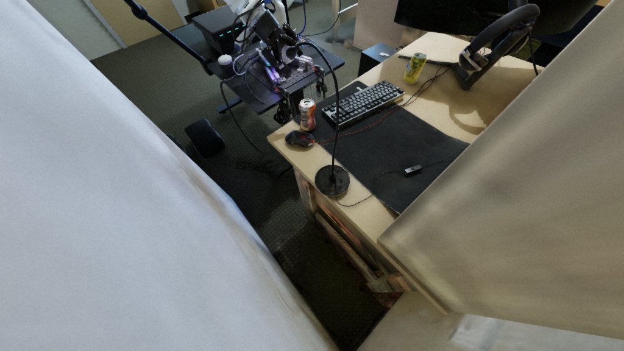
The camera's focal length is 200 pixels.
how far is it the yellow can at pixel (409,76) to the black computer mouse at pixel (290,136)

62.7 cm

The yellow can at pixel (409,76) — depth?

90.0 cm

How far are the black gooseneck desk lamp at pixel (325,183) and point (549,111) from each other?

54.2 cm

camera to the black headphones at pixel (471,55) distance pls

70.9 cm

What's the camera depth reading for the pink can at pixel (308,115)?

73.9 cm

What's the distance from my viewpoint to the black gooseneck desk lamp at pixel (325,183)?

66.7 cm

